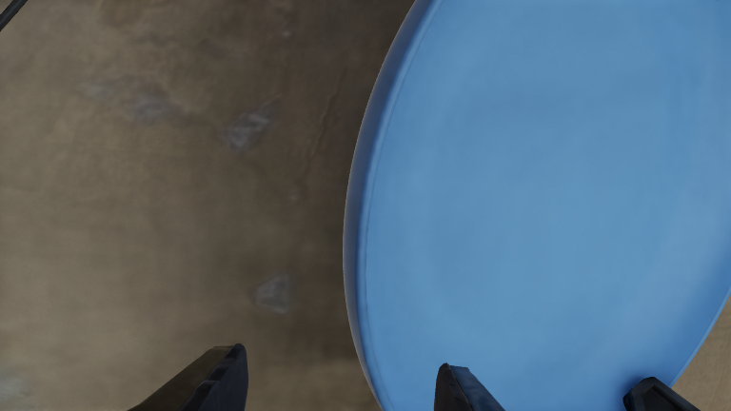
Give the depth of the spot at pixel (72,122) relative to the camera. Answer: 278 millimetres
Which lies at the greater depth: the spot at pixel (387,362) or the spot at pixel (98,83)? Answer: the spot at pixel (98,83)
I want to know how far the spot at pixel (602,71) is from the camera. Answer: 252 millimetres
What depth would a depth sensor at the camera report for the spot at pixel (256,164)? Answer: 305 millimetres
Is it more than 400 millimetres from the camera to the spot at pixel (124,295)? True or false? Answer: false
